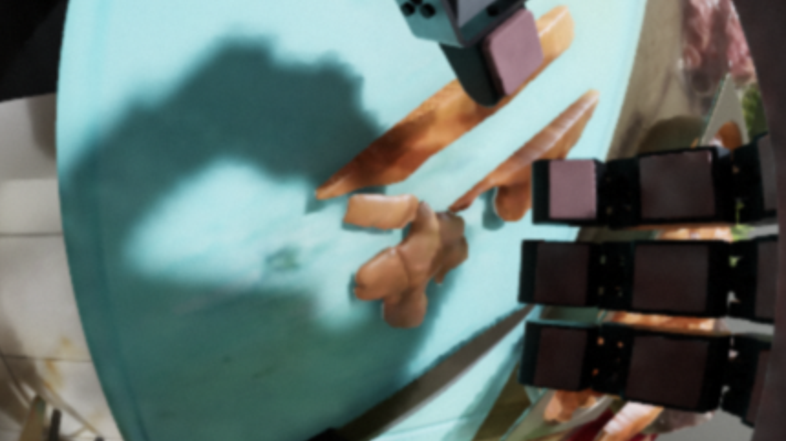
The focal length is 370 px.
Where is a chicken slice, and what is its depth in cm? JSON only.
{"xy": [421, 125], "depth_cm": 14.6}
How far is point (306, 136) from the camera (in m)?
0.147
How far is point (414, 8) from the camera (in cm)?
8.7
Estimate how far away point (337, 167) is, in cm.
15.9
